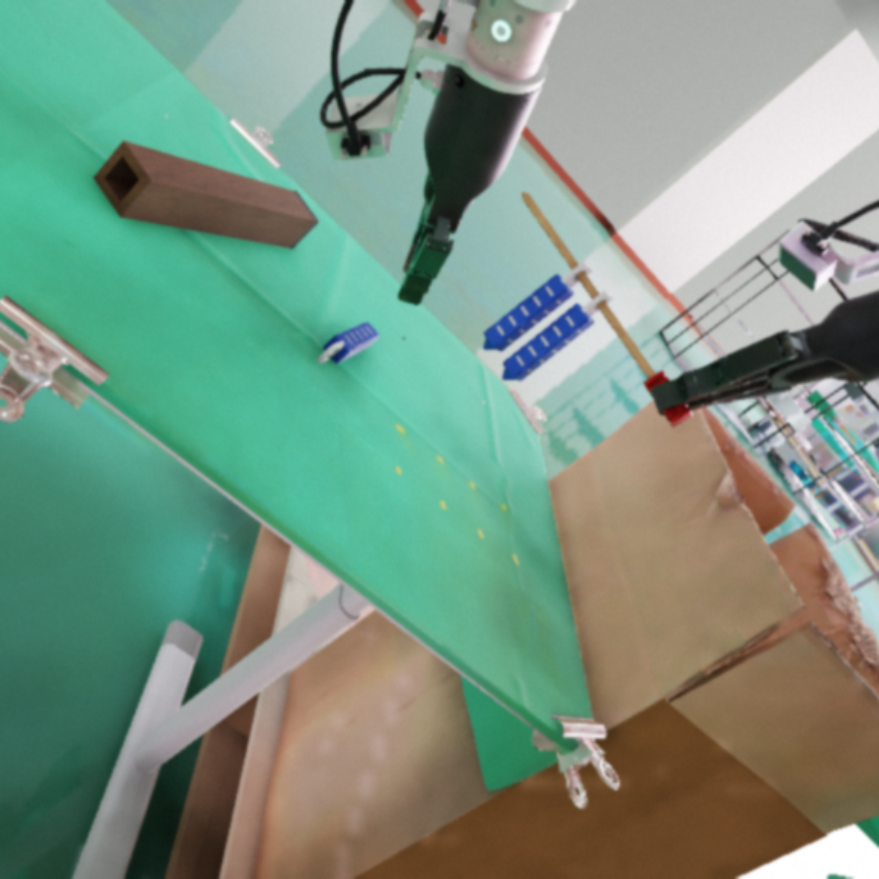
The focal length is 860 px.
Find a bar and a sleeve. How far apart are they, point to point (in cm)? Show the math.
Bar: pixel (655, 380), depth ~ 76.0 cm
Sleeve: pixel (183, 205), depth ~ 72.4 cm
Offset in the image plane ~ 43.1 cm
Depth offset = 76.0 - 72.4 = 3.6 cm
Distance = sqrt(offset in the image plane**2 + depth offset**2) = sqrt(43.1**2 + 3.6**2) = 43.3 cm
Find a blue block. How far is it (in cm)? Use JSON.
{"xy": [336, 348], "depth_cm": 78.9}
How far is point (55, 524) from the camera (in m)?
1.358
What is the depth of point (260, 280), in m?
0.810
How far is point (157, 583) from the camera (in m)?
1.444
